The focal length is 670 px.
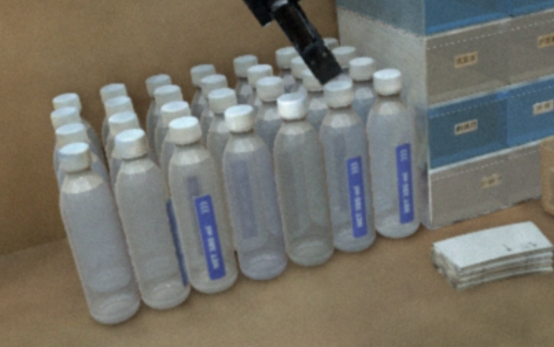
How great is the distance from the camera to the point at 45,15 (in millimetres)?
831

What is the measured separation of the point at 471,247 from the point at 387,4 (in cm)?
29.7

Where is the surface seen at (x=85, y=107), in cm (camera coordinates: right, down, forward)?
(-25.2, -8.7, 88.7)

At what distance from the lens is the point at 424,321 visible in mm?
680

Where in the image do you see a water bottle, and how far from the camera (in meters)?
[343, 185], 0.769 meters

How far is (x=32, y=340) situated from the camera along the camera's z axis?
0.735 meters

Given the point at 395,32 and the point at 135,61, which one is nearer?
the point at 395,32

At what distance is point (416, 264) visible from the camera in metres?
0.774

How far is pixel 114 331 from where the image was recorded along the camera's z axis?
0.732 meters

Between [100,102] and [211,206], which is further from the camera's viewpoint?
[100,102]

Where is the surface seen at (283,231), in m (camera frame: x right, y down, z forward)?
(0.007, 0.066, 0.774)

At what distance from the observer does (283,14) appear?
65.7 cm

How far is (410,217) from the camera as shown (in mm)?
812

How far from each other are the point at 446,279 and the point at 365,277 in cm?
8.9

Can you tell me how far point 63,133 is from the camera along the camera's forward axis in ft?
2.377

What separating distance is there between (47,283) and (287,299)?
314 millimetres

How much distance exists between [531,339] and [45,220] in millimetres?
634

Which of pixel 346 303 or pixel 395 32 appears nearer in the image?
pixel 346 303
